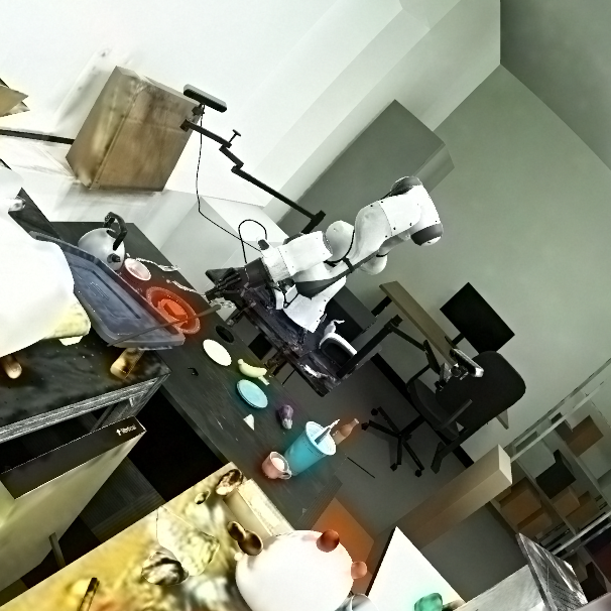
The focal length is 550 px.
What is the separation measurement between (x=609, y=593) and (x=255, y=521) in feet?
2.566

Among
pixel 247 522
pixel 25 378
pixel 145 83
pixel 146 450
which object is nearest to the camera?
pixel 25 378

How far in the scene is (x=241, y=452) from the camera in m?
1.247

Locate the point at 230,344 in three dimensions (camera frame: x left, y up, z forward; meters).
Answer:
(0.225, -0.115, 1.624)

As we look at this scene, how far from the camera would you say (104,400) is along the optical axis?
38.24 inches

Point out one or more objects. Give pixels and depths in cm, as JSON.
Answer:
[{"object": "tall narrow box", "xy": [58, 491], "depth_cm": 96.5}, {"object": "closed cardboard box", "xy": [128, 116], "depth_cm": 173.5}]

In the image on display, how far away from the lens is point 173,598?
0.757 meters

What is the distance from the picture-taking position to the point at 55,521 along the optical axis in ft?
3.706

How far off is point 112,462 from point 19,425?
1.343ft

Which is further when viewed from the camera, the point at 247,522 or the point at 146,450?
the point at 146,450

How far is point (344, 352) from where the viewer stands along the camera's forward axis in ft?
6.749

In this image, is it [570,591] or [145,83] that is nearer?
[570,591]

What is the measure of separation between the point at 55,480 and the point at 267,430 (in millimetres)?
627

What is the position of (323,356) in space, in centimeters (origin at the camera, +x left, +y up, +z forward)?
(-6.7, -19.2, 205.8)

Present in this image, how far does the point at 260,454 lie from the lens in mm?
1298

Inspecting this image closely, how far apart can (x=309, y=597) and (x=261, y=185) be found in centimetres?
163.8

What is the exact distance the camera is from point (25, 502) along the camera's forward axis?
84.3 cm

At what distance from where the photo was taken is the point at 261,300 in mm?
1983
